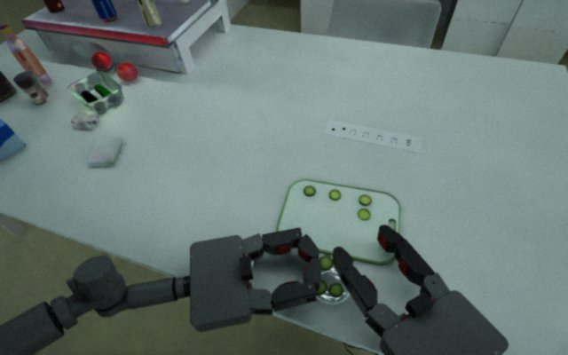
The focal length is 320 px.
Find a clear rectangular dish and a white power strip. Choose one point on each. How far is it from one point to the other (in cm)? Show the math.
Clear rectangular dish: at (114, 88), depth ≈ 119.0 cm
White power strip: at (364, 132), depth ≈ 100.4 cm
Difference in the image plane ≈ 90.6 cm
Depth difference = 119.0 - 100.4 = 18.6 cm
Straight-line distance = √(difference in the image plane² + depth difference²) = √(90.6² + 18.6²) = 92.5 cm
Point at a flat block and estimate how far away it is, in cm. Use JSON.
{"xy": [105, 151], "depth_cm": 99.0}
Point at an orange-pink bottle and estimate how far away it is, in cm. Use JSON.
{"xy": [17, 43], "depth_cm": 114.1}
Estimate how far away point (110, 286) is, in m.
0.597
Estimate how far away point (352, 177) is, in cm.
89.5
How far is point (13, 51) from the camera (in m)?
1.151
